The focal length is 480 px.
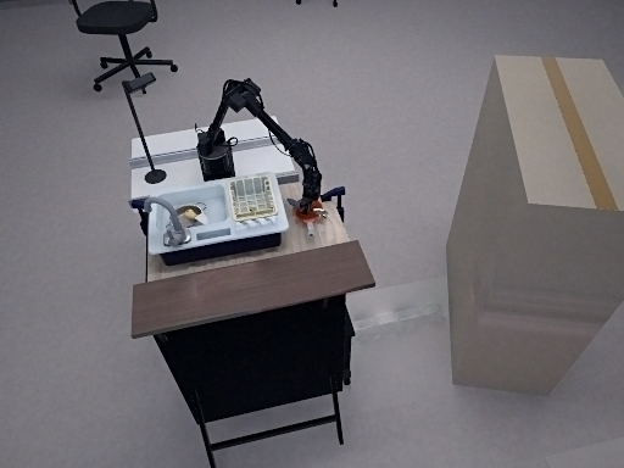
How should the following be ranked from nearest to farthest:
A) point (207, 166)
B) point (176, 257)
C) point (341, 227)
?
point (176, 257) → point (341, 227) → point (207, 166)

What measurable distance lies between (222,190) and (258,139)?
33.9 centimetres

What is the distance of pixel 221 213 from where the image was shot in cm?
147.4

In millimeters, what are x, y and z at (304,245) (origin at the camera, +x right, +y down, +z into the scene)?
(-23, 34, 1409)

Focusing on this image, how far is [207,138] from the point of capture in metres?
1.506

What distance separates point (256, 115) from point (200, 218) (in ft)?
1.136

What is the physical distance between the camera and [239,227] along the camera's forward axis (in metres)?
1.328

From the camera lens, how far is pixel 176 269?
1.358 m

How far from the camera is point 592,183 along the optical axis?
3.913ft

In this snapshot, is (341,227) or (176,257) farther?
(341,227)

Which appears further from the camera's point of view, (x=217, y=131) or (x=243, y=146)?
(x=243, y=146)

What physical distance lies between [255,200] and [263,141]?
345mm

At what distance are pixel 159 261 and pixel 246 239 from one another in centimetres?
27.1

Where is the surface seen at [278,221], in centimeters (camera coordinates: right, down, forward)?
(-9.6, -3.7, 136.3)

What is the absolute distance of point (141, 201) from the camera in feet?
4.966

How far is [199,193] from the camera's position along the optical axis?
4.888ft

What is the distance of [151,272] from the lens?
1355 mm
